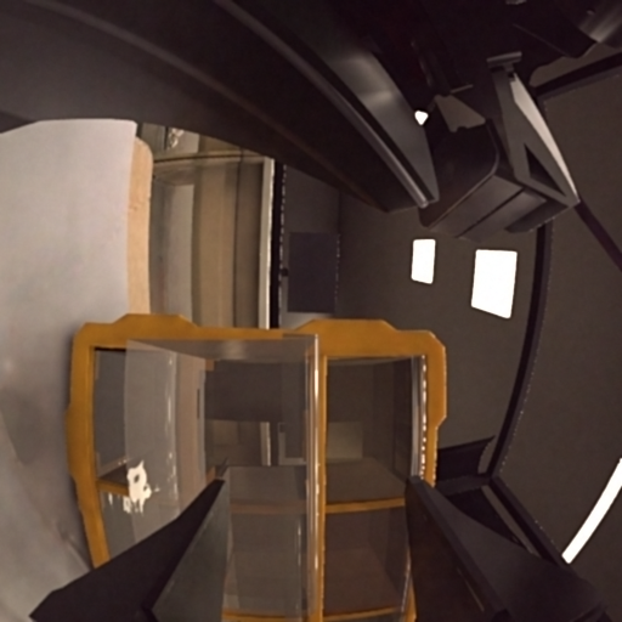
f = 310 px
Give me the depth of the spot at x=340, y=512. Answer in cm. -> 20.0
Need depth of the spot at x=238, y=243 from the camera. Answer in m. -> 1.581
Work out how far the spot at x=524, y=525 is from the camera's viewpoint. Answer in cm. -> 95.6
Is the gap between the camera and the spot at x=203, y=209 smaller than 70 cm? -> No.
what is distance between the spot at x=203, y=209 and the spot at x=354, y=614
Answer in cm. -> 169.3
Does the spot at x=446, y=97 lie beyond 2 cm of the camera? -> Yes.
